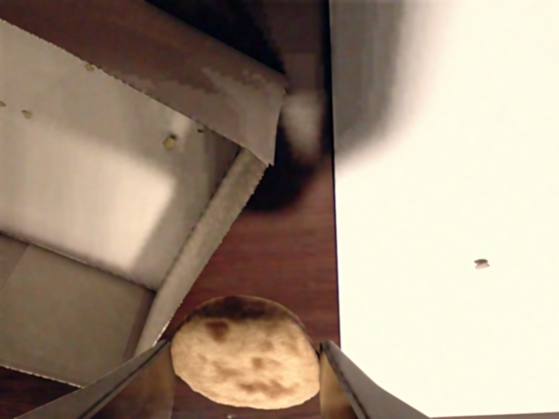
- deeper object, the surface at (33, 58) vs the surface at (385, 276): surface at (385, 276)
- farther from camera (the round cookie seen at (250, 344) vs the surface at (110, 412)): round cookie seen at (250, 344)
- the surface at (348, 121) depth from viewpoint (mm): 151
- Distance (the round cookie seen at (250, 344), the surface at (348, 121)) (mm): 73
